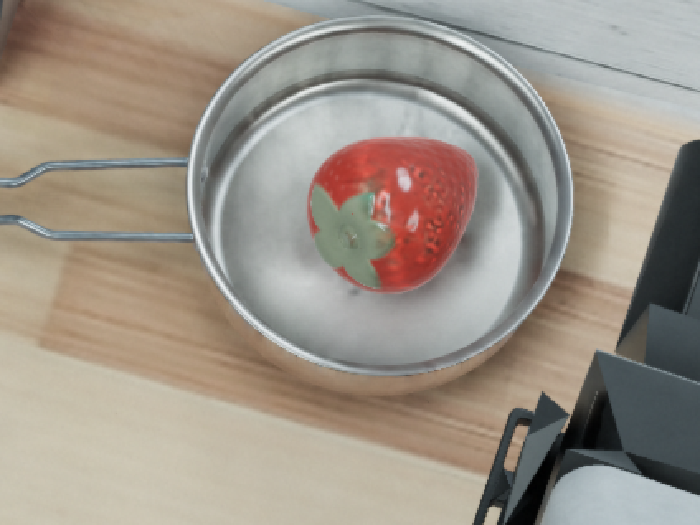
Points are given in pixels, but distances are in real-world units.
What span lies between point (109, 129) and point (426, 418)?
0.112 m

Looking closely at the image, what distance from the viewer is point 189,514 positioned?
4.191ft

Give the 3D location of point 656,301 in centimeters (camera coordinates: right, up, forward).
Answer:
(6.4, -0.8, 106.6)

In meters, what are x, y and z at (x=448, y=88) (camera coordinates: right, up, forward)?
(0.025, 0.045, 1.321)

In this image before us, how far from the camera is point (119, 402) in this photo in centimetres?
128.7

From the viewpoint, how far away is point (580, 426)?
0.994 meters

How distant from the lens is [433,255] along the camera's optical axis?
4.188 ft

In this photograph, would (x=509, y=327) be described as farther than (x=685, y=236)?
Yes

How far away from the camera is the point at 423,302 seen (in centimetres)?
130.3

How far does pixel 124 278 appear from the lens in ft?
4.266

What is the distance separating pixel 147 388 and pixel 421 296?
74mm

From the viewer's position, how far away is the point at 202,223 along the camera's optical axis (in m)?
1.277

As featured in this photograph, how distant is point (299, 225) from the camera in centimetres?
130.8

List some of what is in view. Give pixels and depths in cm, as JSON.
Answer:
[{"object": "red strawberry", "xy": [408, 236], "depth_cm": 127.1}, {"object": "silver metal pan", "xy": [256, 246], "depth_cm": 130.5}]

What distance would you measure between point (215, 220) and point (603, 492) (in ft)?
1.233

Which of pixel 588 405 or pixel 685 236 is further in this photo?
pixel 685 236

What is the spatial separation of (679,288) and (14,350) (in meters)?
0.275

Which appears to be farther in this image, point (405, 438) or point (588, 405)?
point (405, 438)
